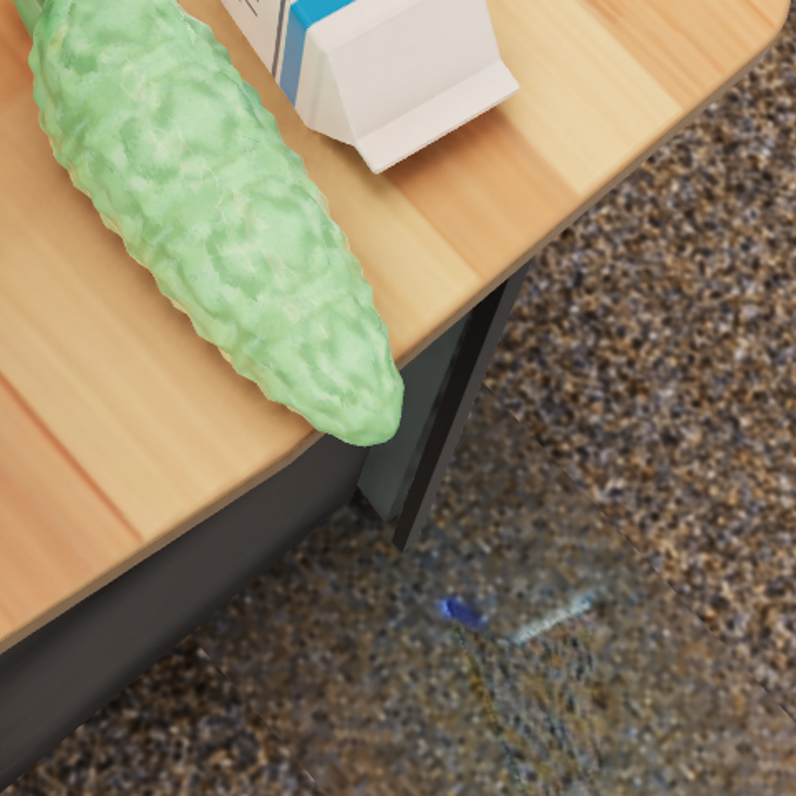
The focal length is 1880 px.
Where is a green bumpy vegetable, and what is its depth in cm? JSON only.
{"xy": [267, 276], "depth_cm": 34.6}
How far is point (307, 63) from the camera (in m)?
0.369
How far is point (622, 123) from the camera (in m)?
0.399
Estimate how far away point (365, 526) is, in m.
0.914
